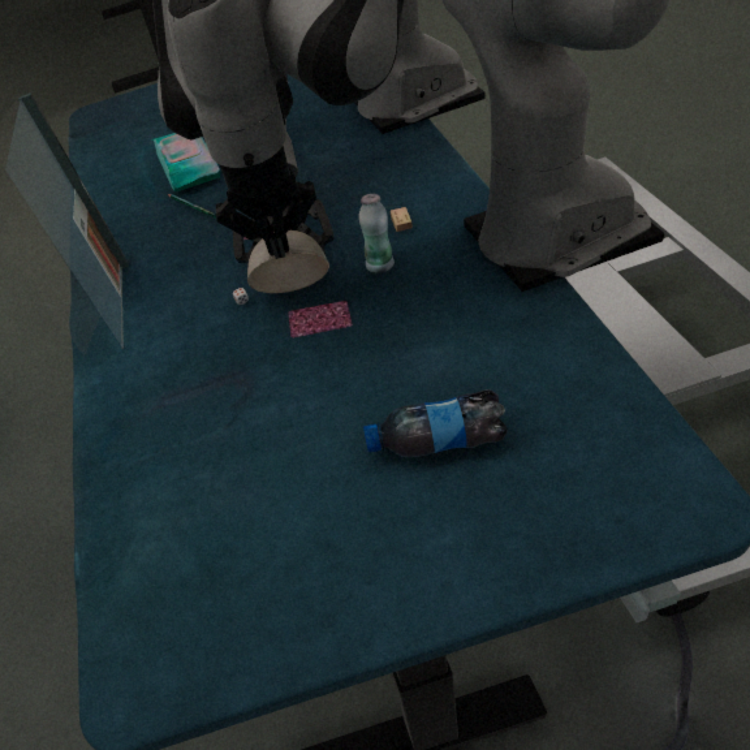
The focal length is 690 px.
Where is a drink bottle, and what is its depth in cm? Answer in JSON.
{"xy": [469, 430], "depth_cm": 72.4}
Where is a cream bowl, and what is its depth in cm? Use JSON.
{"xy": [305, 271], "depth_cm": 100.4}
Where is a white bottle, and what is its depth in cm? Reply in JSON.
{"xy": [379, 236], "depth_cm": 95.7}
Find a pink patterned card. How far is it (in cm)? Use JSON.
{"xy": [300, 318], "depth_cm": 96.5}
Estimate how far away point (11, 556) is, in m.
1.686
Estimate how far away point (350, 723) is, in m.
1.269
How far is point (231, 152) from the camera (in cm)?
72.6
